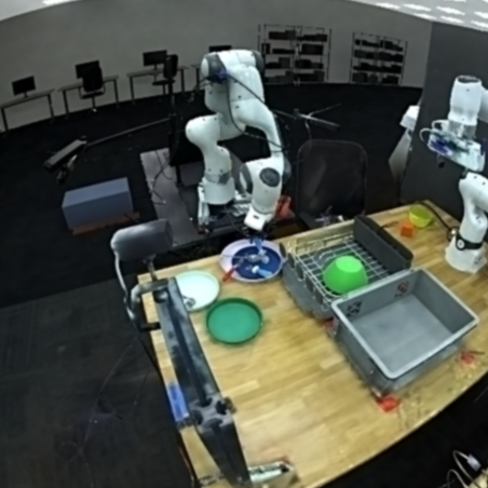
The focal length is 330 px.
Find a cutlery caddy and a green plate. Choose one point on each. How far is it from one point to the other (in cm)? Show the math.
Cutlery caddy: pixel (387, 246), depth ≈ 110.1 cm
Green plate: pixel (239, 327), depth ≈ 97.5 cm
Difference in the image plane ≈ 55.9 cm
Depth difference = 110.1 − 97.5 = 12.6 cm
Straight-line distance = √(difference in the image plane² + depth difference²) = √(55.9² + 12.6²) = 57.3 cm
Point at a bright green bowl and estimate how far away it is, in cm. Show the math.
Pixel: (351, 279)
Edge pixels: (324, 282), (363, 266)
Apparent span = √((363 − 324)² + (282 − 266)²) = 42 px
Physical span ≈ 14.2 cm
Distance from the camera = focal length × physical span ÷ apparent span = 330 × 14.2 ÷ 42 = 111.6 cm
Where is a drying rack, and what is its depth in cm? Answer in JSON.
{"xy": [320, 296], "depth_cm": 92.8}
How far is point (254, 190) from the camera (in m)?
1.033
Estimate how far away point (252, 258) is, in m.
1.240
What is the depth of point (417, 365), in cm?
75.7
